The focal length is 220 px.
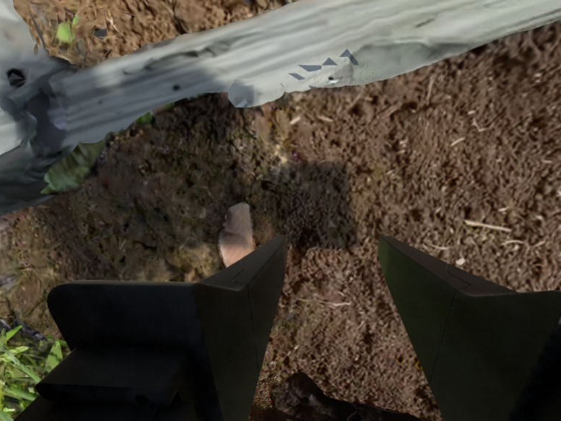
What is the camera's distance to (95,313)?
44 mm

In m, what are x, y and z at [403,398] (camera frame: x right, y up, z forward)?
(0.099, -0.149, 0.167)

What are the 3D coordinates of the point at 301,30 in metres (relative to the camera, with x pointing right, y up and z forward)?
(0.011, 0.090, 0.109)

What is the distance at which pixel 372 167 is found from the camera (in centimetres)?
14.5

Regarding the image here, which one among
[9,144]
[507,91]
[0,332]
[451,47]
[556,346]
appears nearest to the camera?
[556,346]

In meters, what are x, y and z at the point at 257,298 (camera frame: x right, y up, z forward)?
(-0.006, -0.027, 0.070)

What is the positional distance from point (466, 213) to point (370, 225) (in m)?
0.066

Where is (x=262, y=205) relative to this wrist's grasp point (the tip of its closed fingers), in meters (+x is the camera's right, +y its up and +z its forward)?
(-0.039, 0.021, 0.056)

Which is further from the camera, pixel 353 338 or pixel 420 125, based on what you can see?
pixel 353 338

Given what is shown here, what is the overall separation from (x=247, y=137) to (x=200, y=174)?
0.150 feet

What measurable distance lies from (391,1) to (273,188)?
116mm

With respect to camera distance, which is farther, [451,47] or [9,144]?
[9,144]

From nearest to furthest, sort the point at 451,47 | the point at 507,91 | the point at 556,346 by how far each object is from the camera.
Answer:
1. the point at 556,346
2. the point at 451,47
3. the point at 507,91

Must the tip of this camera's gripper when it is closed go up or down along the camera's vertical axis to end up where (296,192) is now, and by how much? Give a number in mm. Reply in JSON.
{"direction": "up", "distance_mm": 31}

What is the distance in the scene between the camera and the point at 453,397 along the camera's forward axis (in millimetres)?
55

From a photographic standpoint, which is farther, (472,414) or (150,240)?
(150,240)

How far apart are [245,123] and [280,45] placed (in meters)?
0.049

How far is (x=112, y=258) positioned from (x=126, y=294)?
0.174 metres

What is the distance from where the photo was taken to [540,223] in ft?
0.422

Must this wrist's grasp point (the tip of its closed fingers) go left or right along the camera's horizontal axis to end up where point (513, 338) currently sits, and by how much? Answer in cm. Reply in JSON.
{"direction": "right", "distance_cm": 1.8}

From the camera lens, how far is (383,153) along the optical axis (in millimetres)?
140

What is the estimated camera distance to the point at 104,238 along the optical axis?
180 millimetres

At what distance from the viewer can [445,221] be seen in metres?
0.141

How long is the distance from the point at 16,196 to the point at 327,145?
175mm

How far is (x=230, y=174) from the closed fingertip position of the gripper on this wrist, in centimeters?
9.3

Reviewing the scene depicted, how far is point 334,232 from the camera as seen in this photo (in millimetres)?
158

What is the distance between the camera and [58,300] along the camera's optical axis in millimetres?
45
